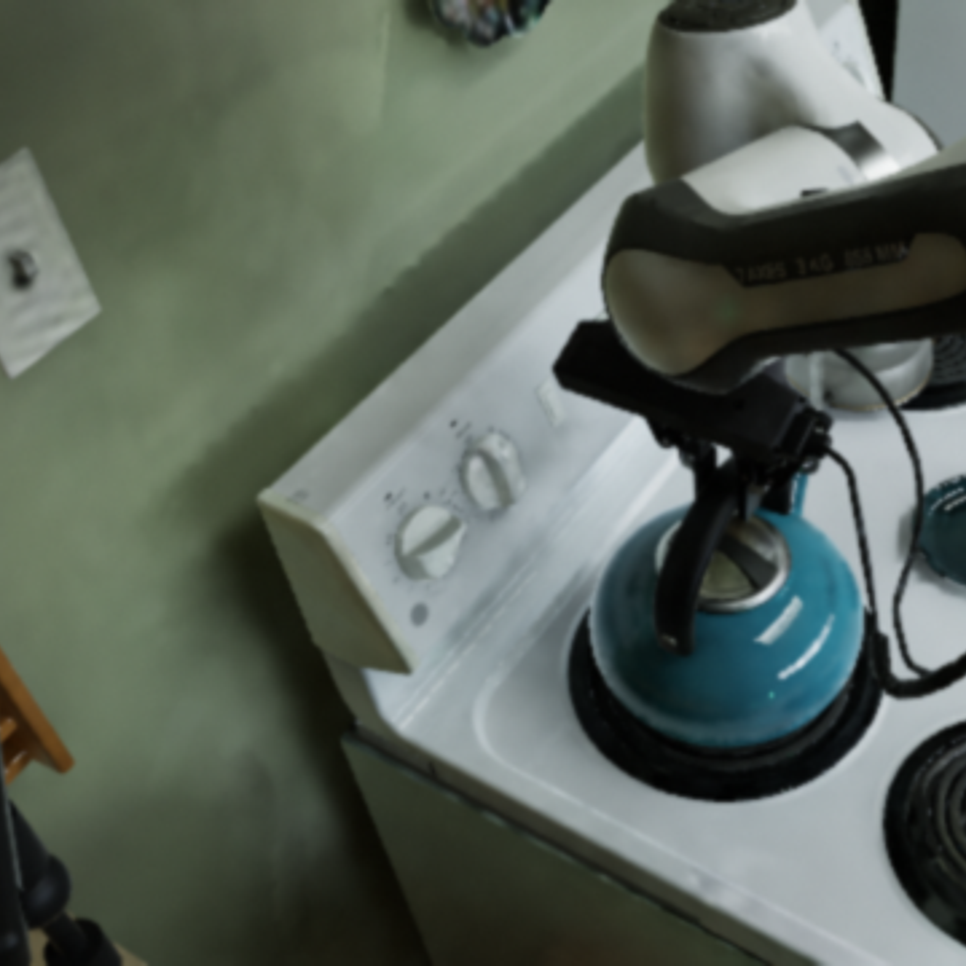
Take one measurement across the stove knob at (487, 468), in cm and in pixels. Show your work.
Actual size ≈ 5.2 cm
Opposite edges: (477, 439), (502, 507)
Apparent size = sqrt((502 - 477)^2 + (507 - 439)^2) = 72 px
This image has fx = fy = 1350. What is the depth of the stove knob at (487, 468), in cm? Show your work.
Depth = focal length * actual size / apparent size = 1350 * 5.2 / 72 = 97.5 cm
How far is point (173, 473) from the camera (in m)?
0.90
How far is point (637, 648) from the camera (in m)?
0.93
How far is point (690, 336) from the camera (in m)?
0.59
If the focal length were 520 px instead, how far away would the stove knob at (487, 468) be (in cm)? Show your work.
Depth = focal length * actual size / apparent size = 520 * 5.2 / 72 = 37.6 cm
